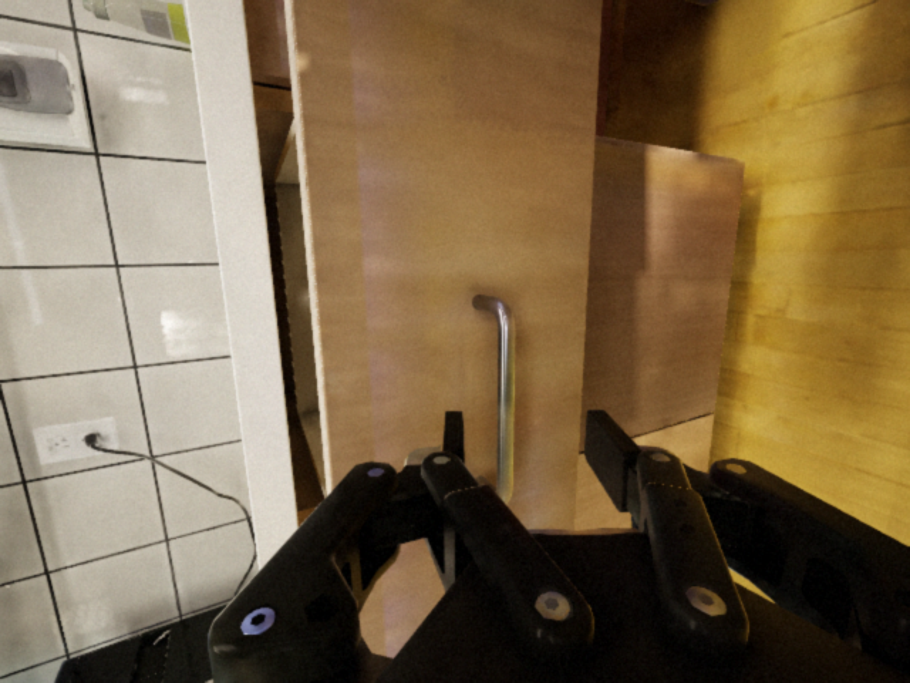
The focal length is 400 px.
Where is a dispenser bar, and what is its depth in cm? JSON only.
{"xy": [49, 88], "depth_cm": 62.1}
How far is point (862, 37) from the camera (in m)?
0.589
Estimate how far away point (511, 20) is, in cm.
18.7
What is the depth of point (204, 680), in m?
0.724
